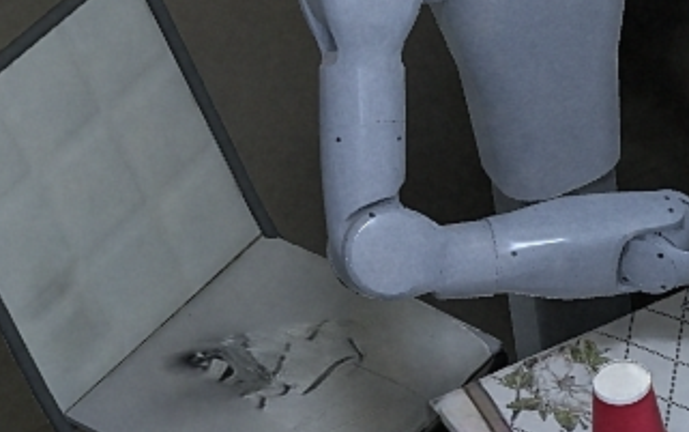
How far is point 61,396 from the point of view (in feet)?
16.977

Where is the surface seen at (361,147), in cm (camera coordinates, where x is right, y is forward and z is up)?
(1.8, 445.2, 7.3)

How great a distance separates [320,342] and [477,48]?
772mm

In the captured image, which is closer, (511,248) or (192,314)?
(511,248)

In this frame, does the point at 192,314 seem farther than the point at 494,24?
Yes

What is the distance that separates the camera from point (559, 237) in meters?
4.491

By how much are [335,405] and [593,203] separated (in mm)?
724

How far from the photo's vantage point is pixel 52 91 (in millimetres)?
5131

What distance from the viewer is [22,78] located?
16.733 feet

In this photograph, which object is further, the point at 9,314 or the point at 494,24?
the point at 9,314

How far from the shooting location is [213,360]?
5.221m

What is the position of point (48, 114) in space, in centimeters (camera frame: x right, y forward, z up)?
(-36.0, 512.9, 12.3)

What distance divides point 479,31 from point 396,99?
13.3cm

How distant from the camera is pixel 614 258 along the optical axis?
451.7cm

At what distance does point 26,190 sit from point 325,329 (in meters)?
0.418

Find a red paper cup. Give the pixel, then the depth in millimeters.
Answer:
(623, 398), 4536 millimeters

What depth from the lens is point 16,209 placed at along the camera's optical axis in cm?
510.7

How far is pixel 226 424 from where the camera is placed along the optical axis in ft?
16.864
